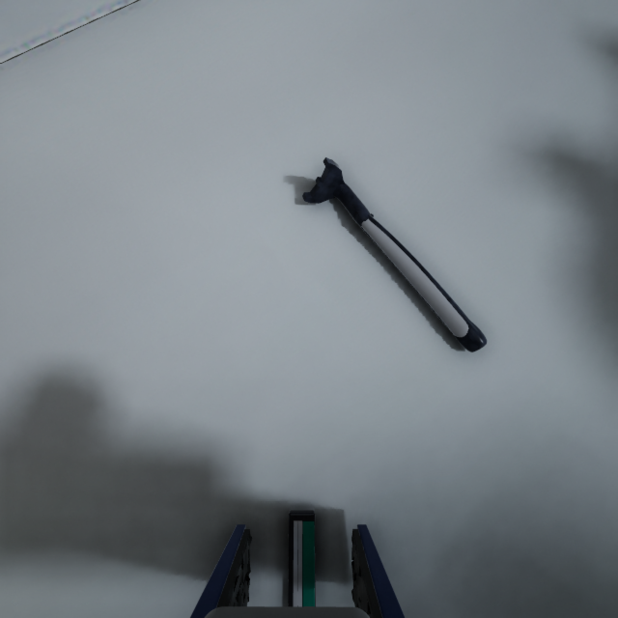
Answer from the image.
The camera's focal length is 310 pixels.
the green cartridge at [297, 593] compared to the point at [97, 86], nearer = The green cartridge at [297, 593]
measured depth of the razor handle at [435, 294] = 14.5 cm
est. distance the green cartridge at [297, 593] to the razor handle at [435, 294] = 13.7 cm
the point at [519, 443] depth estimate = 13.9 cm
